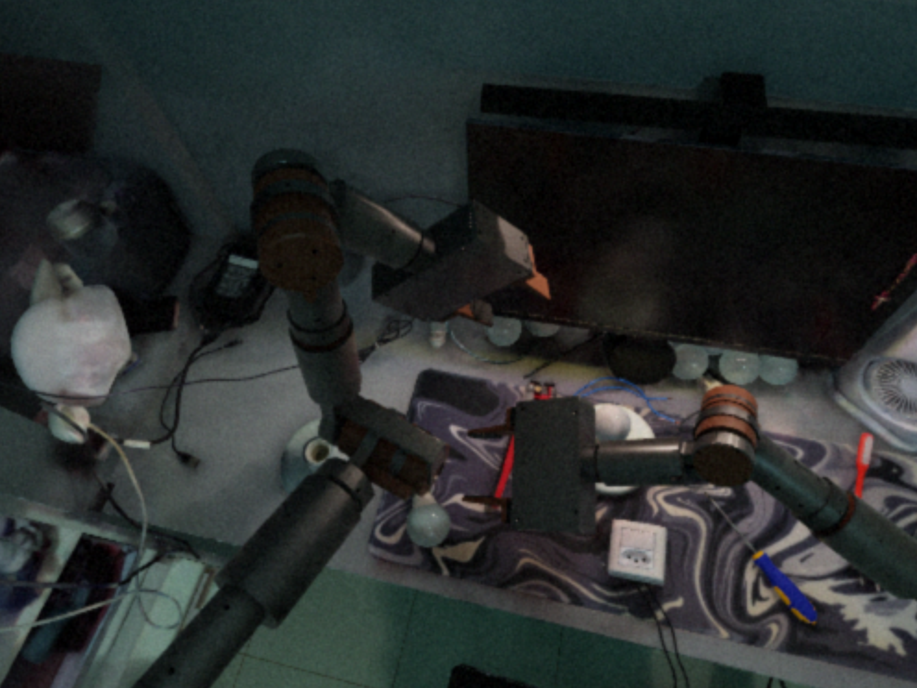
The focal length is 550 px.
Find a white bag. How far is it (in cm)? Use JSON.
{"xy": [63, 322], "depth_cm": 72.3}
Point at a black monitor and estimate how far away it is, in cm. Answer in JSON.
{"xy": [845, 222], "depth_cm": 59.6}
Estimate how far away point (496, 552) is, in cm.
76.5
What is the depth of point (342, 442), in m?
0.616
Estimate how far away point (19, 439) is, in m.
0.679
